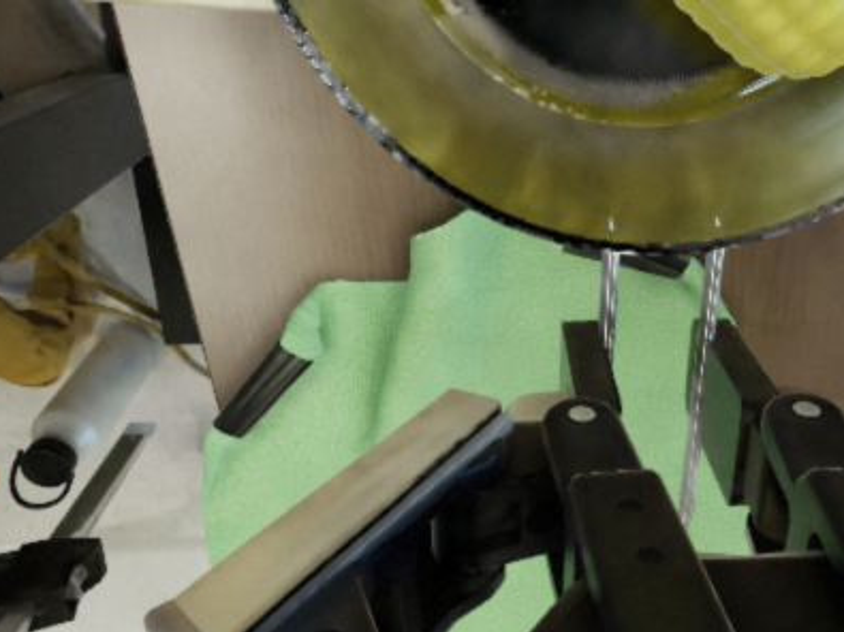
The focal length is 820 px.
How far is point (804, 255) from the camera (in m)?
0.33
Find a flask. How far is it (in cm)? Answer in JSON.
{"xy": [131, 346], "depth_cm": 101.5}
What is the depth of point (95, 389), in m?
0.92
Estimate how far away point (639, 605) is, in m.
0.08
